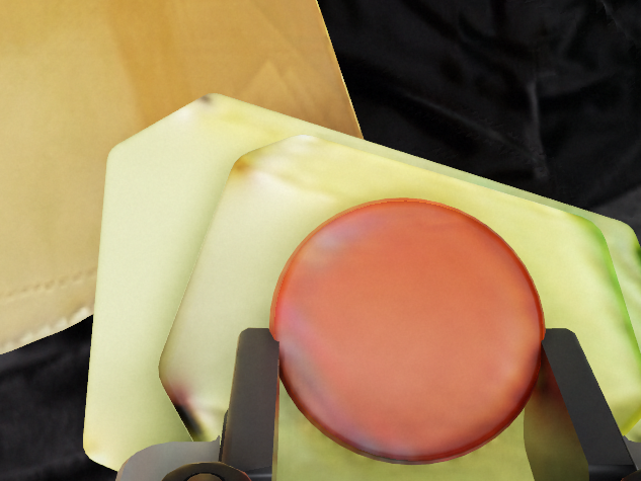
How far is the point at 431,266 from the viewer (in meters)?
0.154

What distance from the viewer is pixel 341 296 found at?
6.02 inches

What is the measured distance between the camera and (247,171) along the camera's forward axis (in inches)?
7.20

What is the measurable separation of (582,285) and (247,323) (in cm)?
5.9

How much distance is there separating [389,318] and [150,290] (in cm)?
6.2

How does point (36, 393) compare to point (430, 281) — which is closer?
point (430, 281)

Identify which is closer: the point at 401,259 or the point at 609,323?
the point at 401,259

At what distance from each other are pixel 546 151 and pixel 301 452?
1052 millimetres

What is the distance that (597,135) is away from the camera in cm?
118.8

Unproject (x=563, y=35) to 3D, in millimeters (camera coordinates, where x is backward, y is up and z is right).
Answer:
(-1198, 238, 282)

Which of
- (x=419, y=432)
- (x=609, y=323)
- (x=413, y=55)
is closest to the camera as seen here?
(x=419, y=432)

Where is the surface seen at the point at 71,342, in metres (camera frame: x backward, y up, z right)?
(-0.286, -0.028, -0.069)

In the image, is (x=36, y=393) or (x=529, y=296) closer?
(x=529, y=296)

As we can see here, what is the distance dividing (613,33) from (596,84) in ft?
0.196

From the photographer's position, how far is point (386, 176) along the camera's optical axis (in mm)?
183

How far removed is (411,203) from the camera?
15.5 centimetres

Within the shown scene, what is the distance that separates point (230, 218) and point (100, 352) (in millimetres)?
38

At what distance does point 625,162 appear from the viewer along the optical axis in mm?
1182

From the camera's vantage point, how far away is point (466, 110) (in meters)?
1.188

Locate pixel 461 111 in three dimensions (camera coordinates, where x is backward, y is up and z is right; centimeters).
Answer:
(-118.5, 14.8, 16.1)

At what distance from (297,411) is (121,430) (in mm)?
37

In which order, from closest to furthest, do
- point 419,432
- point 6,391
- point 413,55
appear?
point 419,432 → point 6,391 → point 413,55

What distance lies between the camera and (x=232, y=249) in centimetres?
18.2
